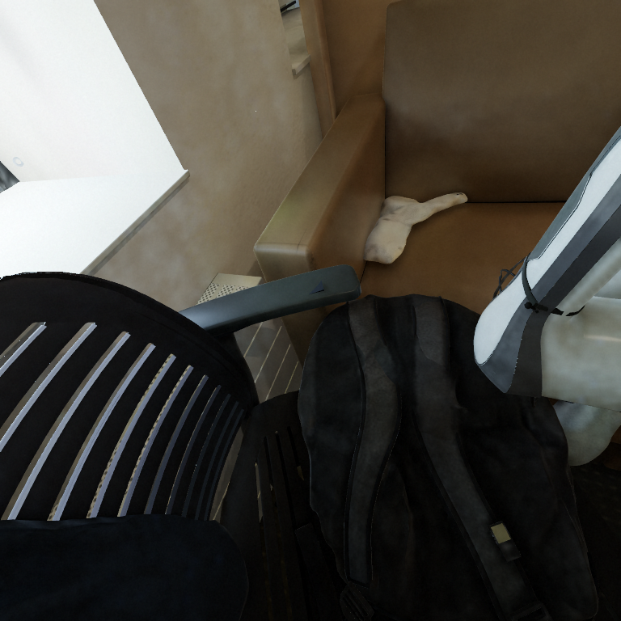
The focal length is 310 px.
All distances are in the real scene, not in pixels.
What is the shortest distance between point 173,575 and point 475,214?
863 mm

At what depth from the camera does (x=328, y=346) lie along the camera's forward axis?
0.52 meters

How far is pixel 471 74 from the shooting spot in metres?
0.66

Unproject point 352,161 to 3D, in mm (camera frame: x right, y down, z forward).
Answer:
(82, -289, 594)

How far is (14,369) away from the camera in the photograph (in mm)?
203

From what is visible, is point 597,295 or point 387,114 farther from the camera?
point 387,114

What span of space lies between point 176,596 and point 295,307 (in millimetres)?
281

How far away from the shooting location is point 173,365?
1.004 ft

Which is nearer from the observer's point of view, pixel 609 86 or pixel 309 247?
pixel 309 247

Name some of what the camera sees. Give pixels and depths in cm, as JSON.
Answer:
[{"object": "black chair", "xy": [232, 377], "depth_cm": 38.1}]

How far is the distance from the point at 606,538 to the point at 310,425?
1.223ft

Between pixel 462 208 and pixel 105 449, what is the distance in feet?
2.87

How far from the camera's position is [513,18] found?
605 millimetres

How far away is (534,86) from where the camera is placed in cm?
63.2

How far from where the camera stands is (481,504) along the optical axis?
13.41 inches

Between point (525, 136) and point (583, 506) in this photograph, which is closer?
point (583, 506)

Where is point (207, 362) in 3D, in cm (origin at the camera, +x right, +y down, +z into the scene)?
(-11.5, 5.8, 34.4)

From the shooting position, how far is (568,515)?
12.69 inches
